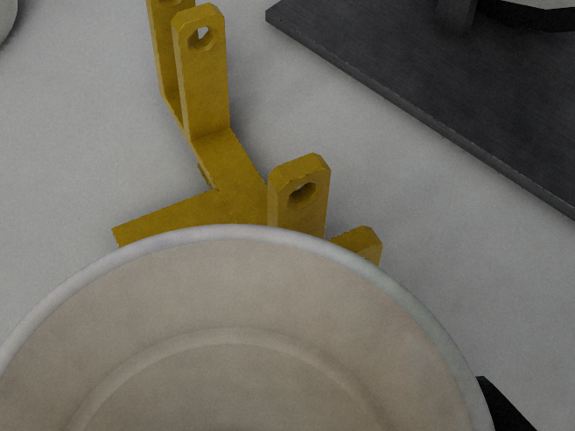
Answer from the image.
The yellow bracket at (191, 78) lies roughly 7.0 inches from the fingertips.
